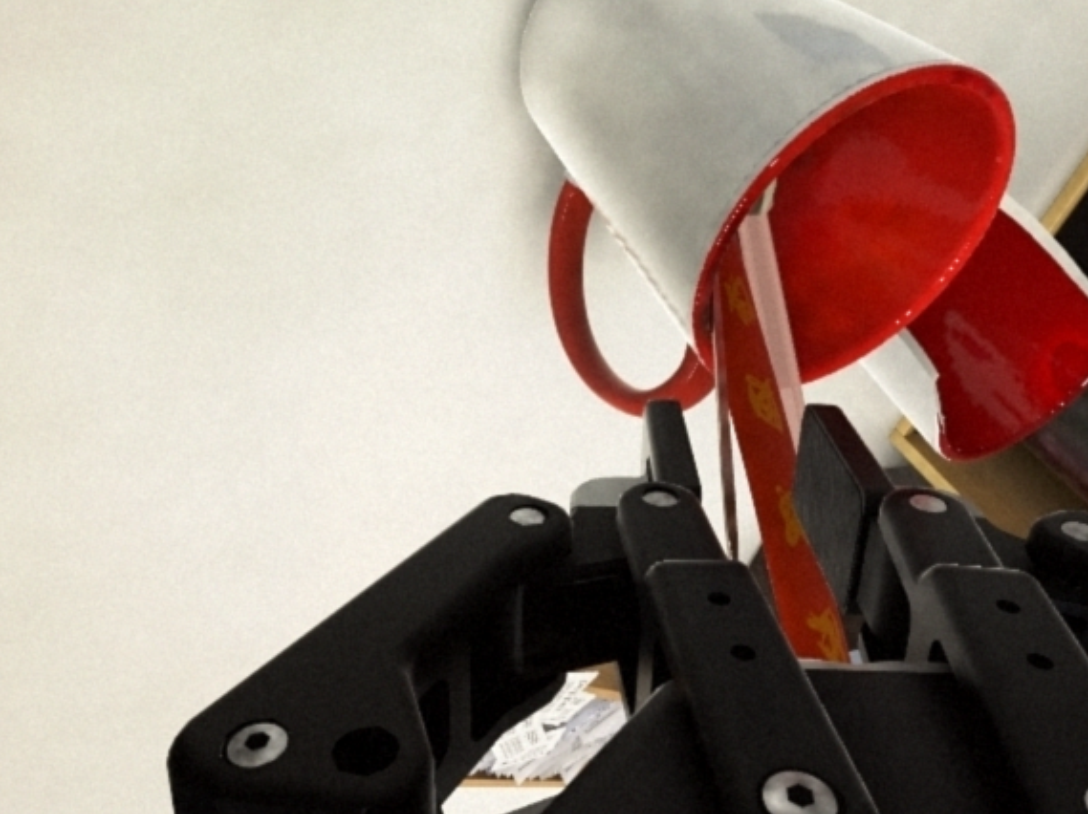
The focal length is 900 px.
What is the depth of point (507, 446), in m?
0.391
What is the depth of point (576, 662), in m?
0.122
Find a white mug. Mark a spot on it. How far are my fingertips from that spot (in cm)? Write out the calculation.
Where the fingertips would meet: pixel (732, 449), depth ≈ 17.2 cm
White mug: pixel (897, 174), depth ≈ 24.4 cm
Forward = object depth - fingertip depth = 24.4 - 17.2 = 7.2 cm
Right of the fingertips ≈ 5.8 cm
Down from the fingertips ≈ -6.7 cm
Straight-line distance = √(forward² + right² + down²) = √(7.2² + 5.8² + (-6.7)²) = 11.4 cm
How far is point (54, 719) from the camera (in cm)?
37.3
